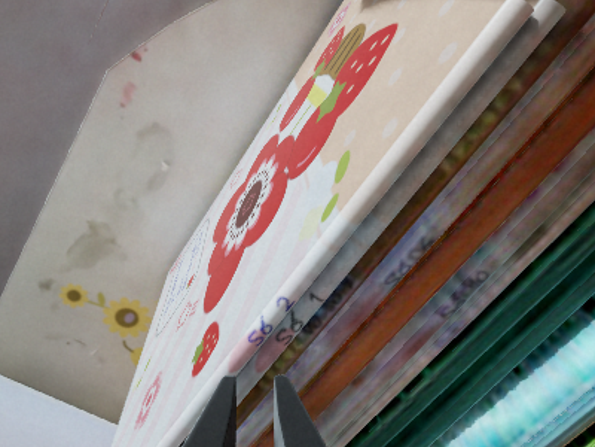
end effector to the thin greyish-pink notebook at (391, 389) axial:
0.5 inches
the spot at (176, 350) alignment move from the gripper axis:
left: 1.2 inches, down: 1.3 inches
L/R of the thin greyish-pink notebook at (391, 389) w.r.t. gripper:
right
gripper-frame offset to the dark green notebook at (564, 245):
right: 2.9 inches, up: 1.4 inches, forward: 0.4 inches
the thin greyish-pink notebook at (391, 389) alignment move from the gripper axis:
right: 1.5 inches, down: 0.5 inches
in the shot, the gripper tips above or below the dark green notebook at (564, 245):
below
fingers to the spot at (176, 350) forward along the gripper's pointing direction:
2.2 inches
